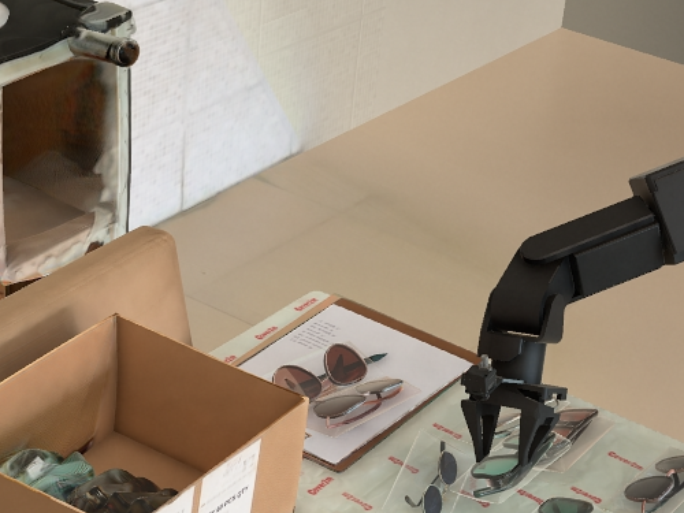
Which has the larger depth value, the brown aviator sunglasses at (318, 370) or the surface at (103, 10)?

That would be the surface at (103, 10).

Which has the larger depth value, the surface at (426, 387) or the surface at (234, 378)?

That would be the surface at (426, 387).

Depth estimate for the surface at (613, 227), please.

The camera is 182 cm from the surface at (613, 227).

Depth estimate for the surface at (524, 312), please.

Depth: 179 cm.

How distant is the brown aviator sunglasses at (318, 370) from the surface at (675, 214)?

They're about 47 cm apart.

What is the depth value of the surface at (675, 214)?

The depth is 182 cm.

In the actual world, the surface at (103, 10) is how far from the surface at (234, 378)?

Just about 121 cm.

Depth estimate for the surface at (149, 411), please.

Roughly 188 cm from the viewpoint.

